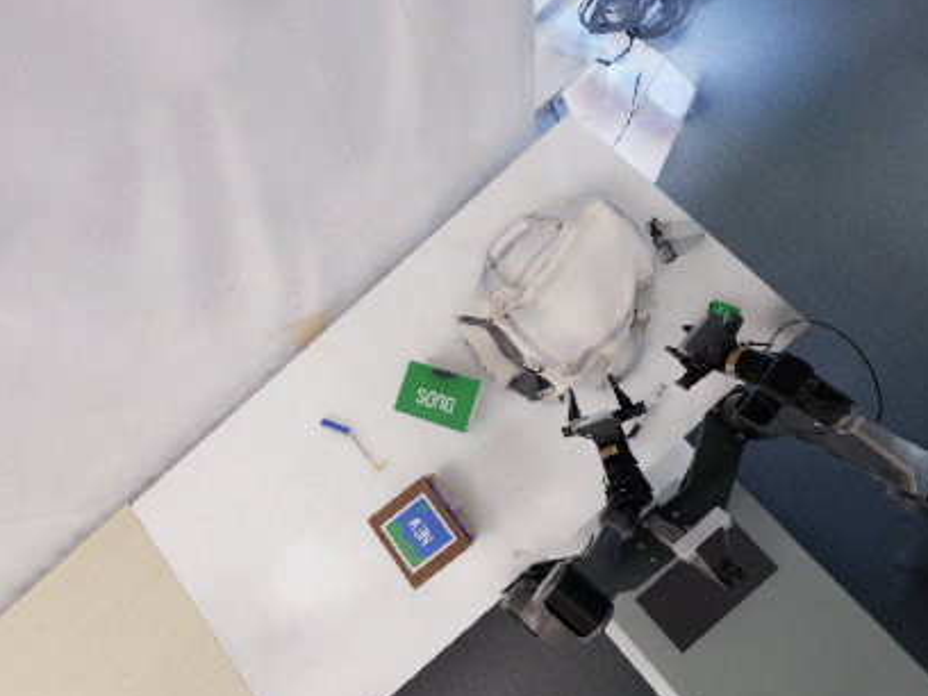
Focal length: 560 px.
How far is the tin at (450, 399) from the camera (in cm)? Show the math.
Real size ≈ 17.7 cm
Edges: (403, 384), (477, 408)
Apparent size = sqrt((477 - 403)^2 + (408 - 384)^2) = 78 px
Distance = focal length * real size / apparent size = 560 * 17.7 / 78 = 127.1 cm
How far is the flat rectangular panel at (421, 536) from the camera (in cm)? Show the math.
Real size ≈ 11.7 cm
Edges: (401, 509), (436, 557)
Apparent size = sqrt((436 - 401)^2 + (557 - 509)^2) = 59 px
Distance = focal length * real size / apparent size = 560 * 11.7 / 59 = 111.1 cm
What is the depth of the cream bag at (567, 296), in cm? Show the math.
Real size ≈ 46.4 cm
Edges: (518, 393), (617, 202)
Apparent size = sqrt((617 - 518)^2 + (393 - 202)^2) = 215 px
Distance = focal length * real size / apparent size = 560 * 46.4 / 215 = 120.9 cm
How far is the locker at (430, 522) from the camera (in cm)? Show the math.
Real size ≈ 18.0 cm
Edges: (391, 554), (460, 500)
Apparent size = sqrt((460 - 391)^2 + (554 - 500)^2) = 88 px
Distance = focal length * real size / apparent size = 560 * 18.0 / 88 = 114.5 cm
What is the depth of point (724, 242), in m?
2.019
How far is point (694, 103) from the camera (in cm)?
212.6
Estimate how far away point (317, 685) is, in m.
1.272
